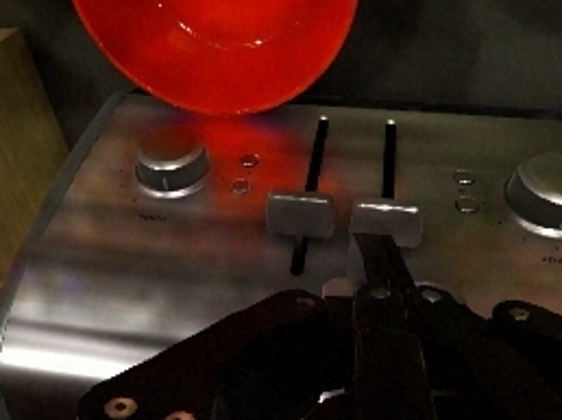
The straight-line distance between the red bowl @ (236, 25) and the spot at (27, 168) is sixteen centimetres.
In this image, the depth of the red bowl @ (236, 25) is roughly thirty centimetres.
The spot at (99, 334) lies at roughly twenty-one centimetres from the camera.
